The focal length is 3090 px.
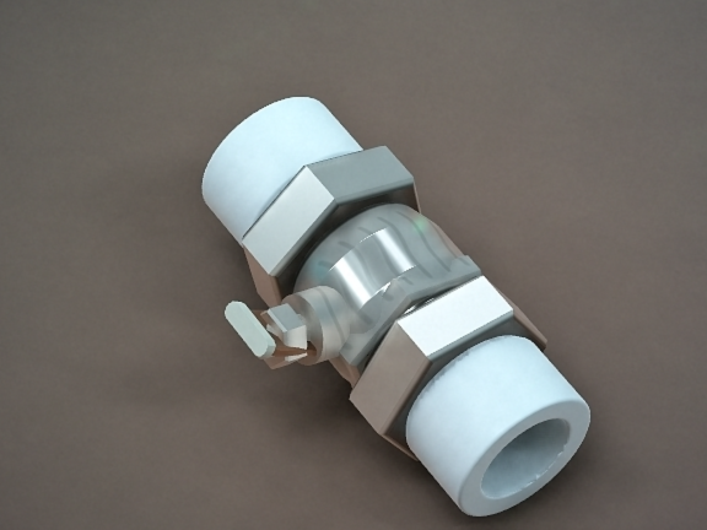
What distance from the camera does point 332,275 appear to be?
2.146 ft

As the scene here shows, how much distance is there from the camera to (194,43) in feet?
2.45

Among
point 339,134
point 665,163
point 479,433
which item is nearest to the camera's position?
point 479,433

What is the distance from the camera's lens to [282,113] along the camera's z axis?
0.68 m

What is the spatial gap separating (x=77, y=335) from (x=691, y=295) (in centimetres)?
13.9

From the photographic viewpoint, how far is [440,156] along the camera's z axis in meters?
0.72

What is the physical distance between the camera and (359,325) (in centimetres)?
65.0

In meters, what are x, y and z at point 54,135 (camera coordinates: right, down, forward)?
(-0.070, -0.030, 0.724)

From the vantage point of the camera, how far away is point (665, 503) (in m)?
0.66

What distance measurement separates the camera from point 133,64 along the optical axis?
0.74 metres

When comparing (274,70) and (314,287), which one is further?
(274,70)

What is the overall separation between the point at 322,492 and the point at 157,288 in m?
0.07

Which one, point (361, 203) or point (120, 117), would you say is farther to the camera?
point (120, 117)

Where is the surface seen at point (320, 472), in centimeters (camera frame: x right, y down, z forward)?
(-0.7, 4.5, 66.3)

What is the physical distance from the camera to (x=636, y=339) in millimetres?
691

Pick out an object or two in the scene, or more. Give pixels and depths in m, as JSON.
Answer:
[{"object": "pipe fitting", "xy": [492, 436], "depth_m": 0.629}]

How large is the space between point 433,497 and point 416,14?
0.15 m

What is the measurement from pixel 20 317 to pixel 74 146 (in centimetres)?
5.3
